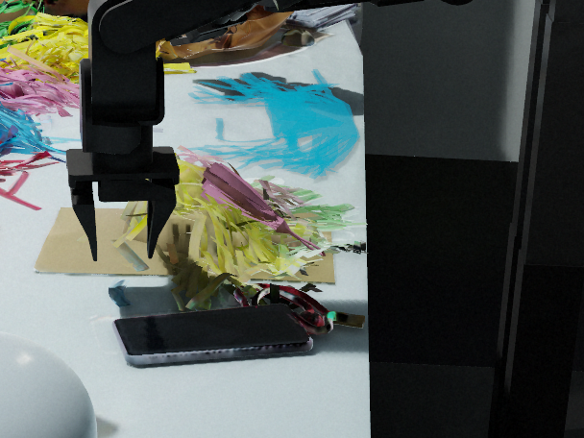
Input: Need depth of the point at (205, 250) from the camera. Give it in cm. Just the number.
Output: 143
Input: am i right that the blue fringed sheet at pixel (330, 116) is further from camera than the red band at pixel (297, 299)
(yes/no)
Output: Yes.
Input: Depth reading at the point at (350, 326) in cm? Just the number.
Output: 131
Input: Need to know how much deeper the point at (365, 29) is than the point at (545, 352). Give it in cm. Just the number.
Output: 197
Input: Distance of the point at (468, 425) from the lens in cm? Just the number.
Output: 214
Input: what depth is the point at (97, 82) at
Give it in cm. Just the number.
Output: 125
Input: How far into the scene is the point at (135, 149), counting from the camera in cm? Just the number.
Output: 129
